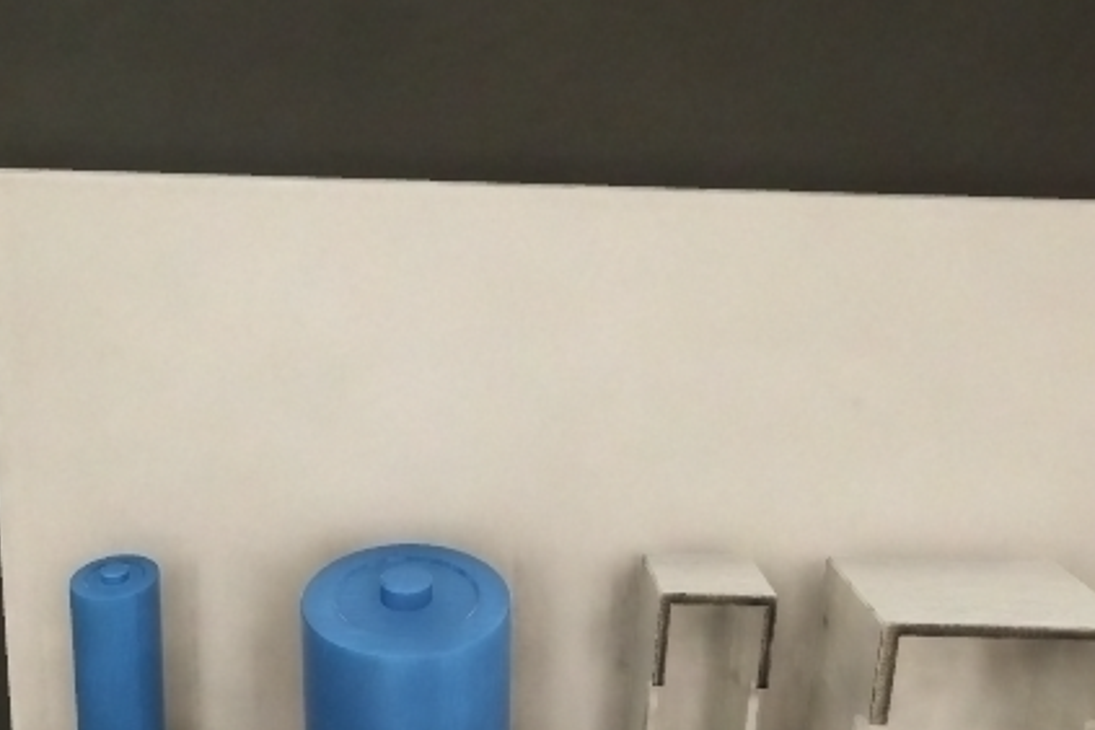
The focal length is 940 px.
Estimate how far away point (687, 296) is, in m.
0.152
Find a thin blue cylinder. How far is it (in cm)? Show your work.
Position in the image: (128, 663)
Edge pixels: (78, 712), (165, 708)
Apparent span = √((165 - 78)² + (712 - 708)²) = 87 px
Real span ≈ 1.4 cm
Distance = focal length · real span / apparent span = 940 · 1.4 / 87 = 15.1 cm
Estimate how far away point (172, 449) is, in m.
0.157
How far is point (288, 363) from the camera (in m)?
0.154
